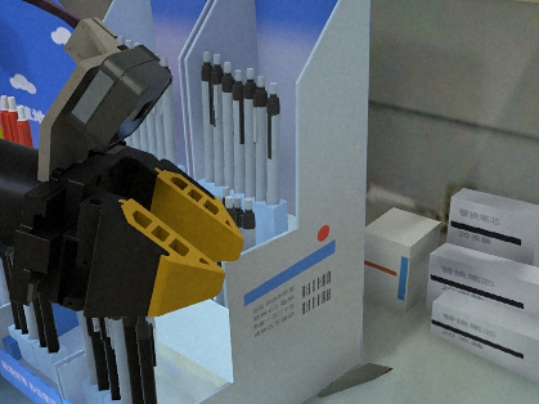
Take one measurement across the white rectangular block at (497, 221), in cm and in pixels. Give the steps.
Real span ≈ 6.5 cm
Edge pixels: (490, 254), (504, 196)
Span in the image = √((504 - 490)² + (254 - 196)²) = 60 px
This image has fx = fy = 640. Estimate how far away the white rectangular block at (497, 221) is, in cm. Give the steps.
Distance from the camera = focal length · real span / span in the image = 640 · 6.5 / 60 = 69.3 cm
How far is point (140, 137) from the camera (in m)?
0.635
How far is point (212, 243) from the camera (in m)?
0.371
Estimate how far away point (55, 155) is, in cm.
31.9
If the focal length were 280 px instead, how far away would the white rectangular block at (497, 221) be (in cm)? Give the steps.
Distance from the camera = focal length · real span / span in the image = 280 · 6.5 / 60 = 30.3 cm
